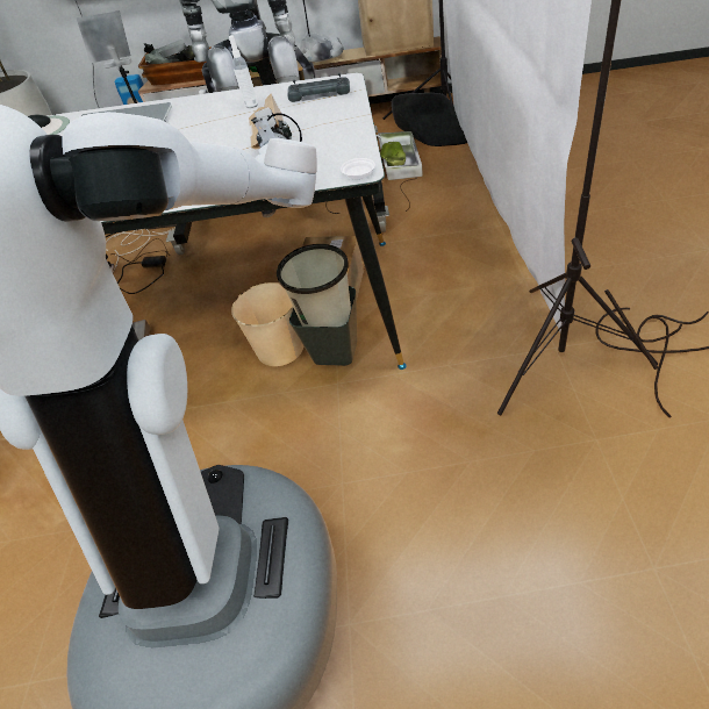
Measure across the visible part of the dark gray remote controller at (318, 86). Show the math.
True size ≈ 20.9 cm
Edges: (287, 91), (349, 83)
Size in pixels = √((349 − 287)² + (91 − 83)²) = 63 px
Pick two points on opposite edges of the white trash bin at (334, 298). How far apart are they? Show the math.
True size ≈ 18.2 cm
Edges: (296, 312), (349, 297)
Size in pixels = √((349 − 296)² + (312 − 297)²) = 55 px
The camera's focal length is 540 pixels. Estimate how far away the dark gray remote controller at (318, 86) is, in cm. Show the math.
Distance = focal length × true size ÷ size in pixels = 540 × 20.9 ÷ 63 = 179.1 cm
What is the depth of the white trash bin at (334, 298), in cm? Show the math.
Distance = focal length × true size ÷ size in pixels = 540 × 18.2 ÷ 55 = 178.7 cm
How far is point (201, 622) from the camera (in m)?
1.064
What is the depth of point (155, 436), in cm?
89.7
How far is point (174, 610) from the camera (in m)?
1.076
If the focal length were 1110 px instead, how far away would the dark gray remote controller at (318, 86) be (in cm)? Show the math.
Distance = focal length × true size ÷ size in pixels = 1110 × 20.9 ÷ 63 = 368.2 cm
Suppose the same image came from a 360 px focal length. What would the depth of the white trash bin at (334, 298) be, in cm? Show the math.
Distance = focal length × true size ÷ size in pixels = 360 × 18.2 ÷ 55 = 119.1 cm
